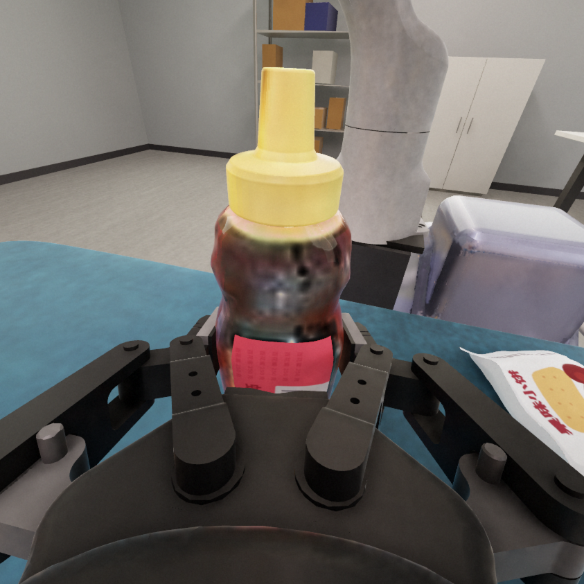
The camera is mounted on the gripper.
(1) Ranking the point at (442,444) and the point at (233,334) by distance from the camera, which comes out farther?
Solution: point at (233,334)
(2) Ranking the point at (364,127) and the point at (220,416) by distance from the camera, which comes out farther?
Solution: point at (364,127)
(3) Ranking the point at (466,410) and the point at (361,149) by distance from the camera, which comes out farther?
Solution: point at (361,149)
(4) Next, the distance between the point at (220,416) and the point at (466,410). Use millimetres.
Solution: 67
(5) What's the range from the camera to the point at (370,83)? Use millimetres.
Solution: 315
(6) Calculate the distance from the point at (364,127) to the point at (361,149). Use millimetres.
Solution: 25
